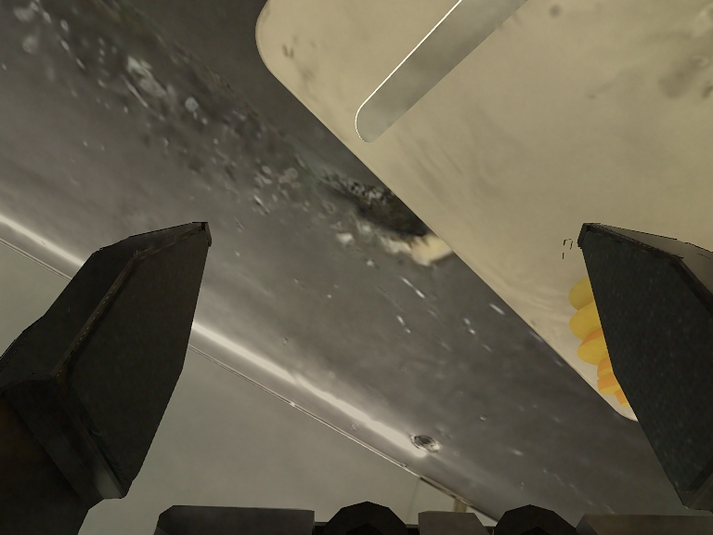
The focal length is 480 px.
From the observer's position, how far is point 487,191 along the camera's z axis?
8.78 inches

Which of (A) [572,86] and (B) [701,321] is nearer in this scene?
(B) [701,321]

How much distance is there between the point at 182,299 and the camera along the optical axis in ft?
0.303

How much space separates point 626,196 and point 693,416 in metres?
0.155

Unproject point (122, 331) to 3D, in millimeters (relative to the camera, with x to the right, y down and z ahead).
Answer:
(-34, 9, 71)

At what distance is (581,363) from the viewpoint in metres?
0.275

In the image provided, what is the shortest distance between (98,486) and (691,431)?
0.285 feet

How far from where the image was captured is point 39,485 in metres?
0.062

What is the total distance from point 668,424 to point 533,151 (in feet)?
0.491

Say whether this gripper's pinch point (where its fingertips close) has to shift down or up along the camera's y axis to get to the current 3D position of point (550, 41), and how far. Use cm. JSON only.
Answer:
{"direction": "up", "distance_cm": 7.3}

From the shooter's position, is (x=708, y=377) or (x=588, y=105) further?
(x=588, y=105)

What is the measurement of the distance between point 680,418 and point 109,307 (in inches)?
3.33

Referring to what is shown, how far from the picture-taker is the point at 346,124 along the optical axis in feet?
0.743

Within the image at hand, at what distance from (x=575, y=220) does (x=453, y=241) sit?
0.193ft

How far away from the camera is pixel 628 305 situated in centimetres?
8.5

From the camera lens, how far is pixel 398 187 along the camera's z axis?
0.239 m

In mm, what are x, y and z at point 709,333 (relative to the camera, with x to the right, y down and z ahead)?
(48, 9, 65)

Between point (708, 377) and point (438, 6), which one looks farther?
point (438, 6)

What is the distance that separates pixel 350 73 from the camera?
0.209 metres

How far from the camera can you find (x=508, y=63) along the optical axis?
7.20 inches

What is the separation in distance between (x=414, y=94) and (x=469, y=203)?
0.059 meters

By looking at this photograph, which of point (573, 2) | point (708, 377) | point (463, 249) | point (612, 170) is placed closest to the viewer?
point (708, 377)

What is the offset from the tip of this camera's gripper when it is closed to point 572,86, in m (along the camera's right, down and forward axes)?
(0.073, -0.060, 0.074)

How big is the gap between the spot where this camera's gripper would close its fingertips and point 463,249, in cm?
15.2

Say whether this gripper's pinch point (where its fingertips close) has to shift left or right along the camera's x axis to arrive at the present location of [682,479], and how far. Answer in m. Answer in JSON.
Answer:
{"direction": "right", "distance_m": 0.040}

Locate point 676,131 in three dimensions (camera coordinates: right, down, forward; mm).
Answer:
(118, -50, 178)

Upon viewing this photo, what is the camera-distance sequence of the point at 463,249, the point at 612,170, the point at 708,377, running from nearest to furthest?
the point at 708,377, the point at 612,170, the point at 463,249
